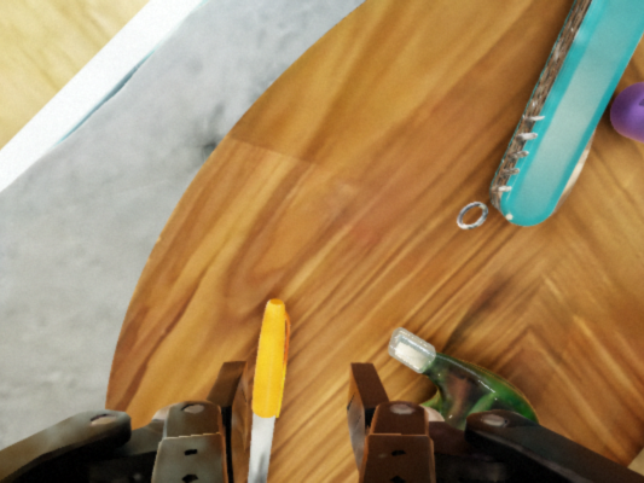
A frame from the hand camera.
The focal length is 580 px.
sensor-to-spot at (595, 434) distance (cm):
25.4
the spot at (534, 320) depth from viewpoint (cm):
23.3
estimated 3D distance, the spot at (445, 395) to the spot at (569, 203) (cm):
8.6
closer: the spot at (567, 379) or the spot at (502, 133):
spot at (502, 133)
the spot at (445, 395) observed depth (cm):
22.9
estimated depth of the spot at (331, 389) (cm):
24.3
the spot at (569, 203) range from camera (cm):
21.5
